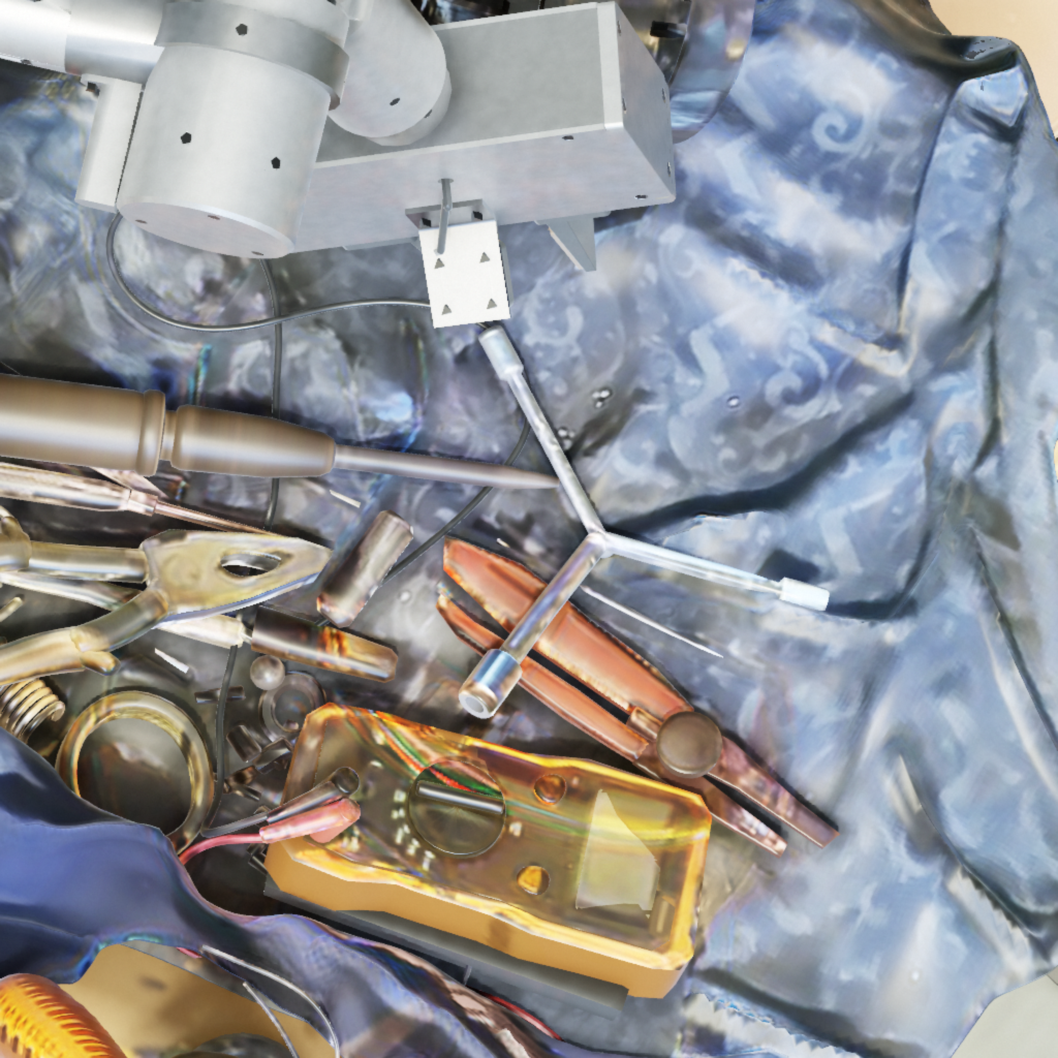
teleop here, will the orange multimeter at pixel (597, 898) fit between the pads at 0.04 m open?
No
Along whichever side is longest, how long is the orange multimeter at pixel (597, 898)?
Around 0.16 m, longest side.
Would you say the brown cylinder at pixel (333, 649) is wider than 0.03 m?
No
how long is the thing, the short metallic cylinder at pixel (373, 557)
around 0.05 m
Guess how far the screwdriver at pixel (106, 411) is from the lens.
Roughly 1.54 m.
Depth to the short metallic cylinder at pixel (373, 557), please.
About 1.54 m.
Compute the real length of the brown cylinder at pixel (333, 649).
close to 0.05 m
